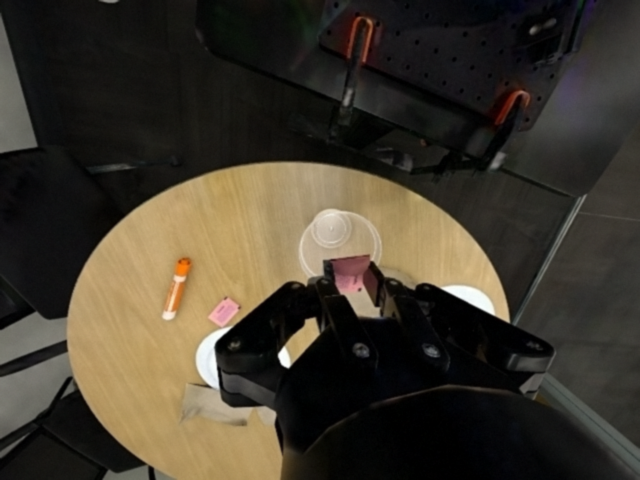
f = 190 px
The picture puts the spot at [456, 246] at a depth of 0.34 metres.
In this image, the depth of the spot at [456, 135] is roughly 0.27 metres.
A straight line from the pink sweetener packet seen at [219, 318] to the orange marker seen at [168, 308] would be 0.08 metres long.
